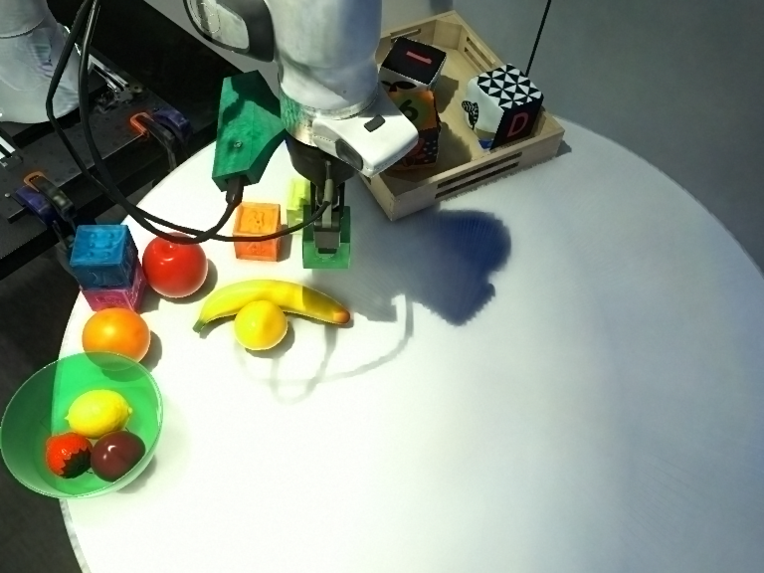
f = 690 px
- Determine whether the blue cube near <104, 246> is wider than 53 millimeters. Format: JSON
- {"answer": true}
- checking depth order, the patterned block near <497, 99> or the round yellow fruit near <264, 329> nearer the camera? Format: JSON
- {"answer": "round yellow fruit"}
- From this photo, how wide is the patterned block near <497, 99>? Report lengths in mm. Format: JSON
- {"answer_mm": 119}
- the round yellow fruit near <264, 329>, width
Report lengths in mm. Format: JSON
- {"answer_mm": 59}
